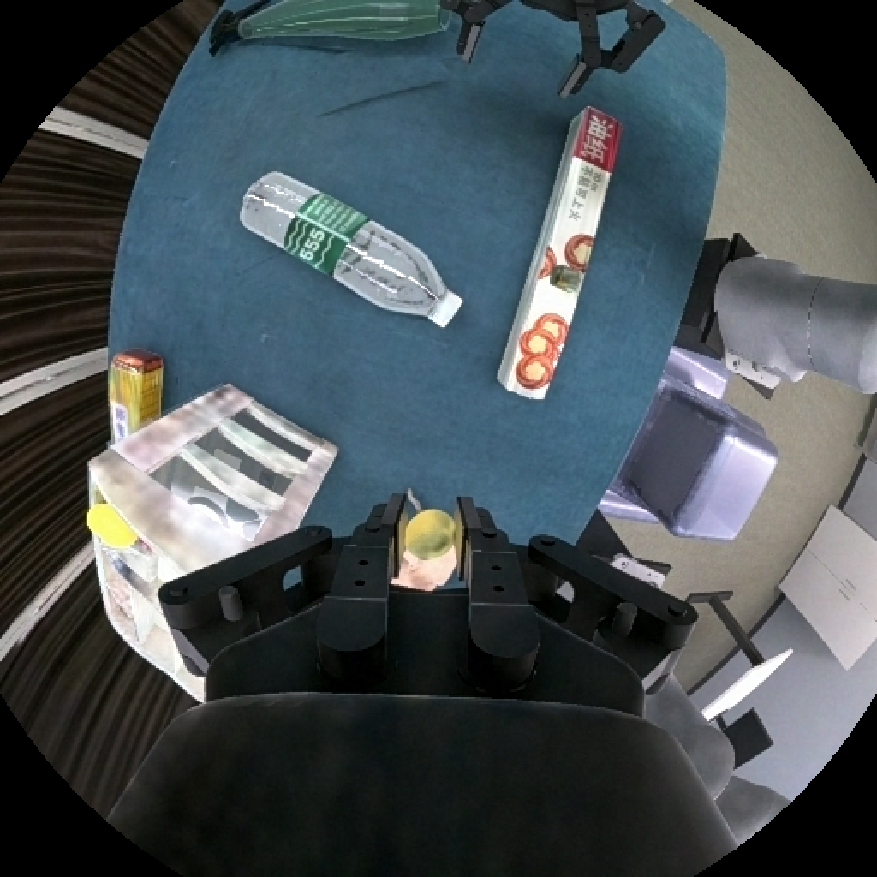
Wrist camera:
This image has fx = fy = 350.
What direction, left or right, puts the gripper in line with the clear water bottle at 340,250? Left.
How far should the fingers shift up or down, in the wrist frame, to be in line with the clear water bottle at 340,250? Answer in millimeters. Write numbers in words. One hundred sixty-six millimetres up.
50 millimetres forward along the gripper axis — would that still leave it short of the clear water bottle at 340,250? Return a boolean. True
